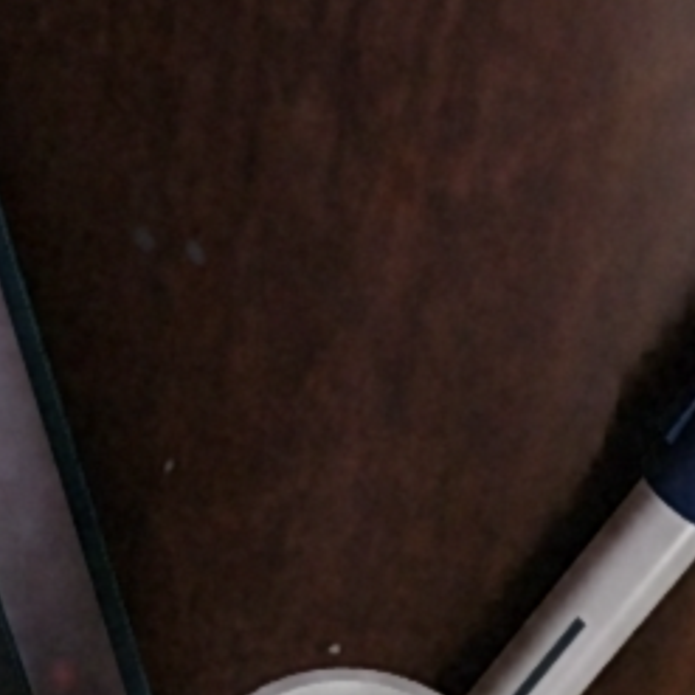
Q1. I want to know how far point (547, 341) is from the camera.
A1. 14.9 cm

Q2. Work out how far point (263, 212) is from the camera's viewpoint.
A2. 14.2 cm

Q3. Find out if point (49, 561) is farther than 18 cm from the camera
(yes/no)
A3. No

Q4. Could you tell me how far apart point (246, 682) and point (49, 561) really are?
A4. 4.2 cm

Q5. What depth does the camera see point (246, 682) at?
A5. 16.9 cm

